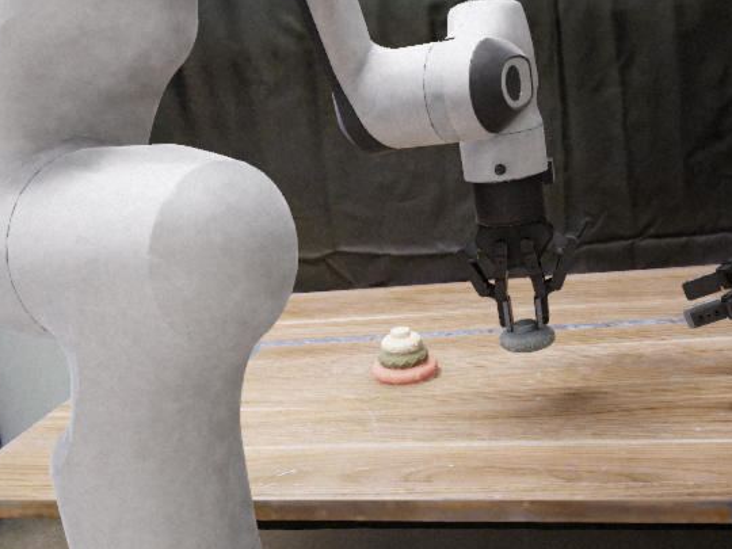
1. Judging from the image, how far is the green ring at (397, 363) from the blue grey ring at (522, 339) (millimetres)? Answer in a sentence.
Between the green ring at (397, 363) and the blue grey ring at (522, 339), the distance is 216 millimetres.
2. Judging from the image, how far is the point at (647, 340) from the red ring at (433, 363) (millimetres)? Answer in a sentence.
Between the point at (647, 340) and the red ring at (433, 363), the distance is 284 millimetres.
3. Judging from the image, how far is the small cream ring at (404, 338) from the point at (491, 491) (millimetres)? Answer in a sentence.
Between the small cream ring at (404, 338) and the point at (491, 491), the distance is 326 millimetres.
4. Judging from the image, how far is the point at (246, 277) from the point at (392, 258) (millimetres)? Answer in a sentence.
Between the point at (246, 277) and the point at (392, 258), the distance is 1156 millimetres.
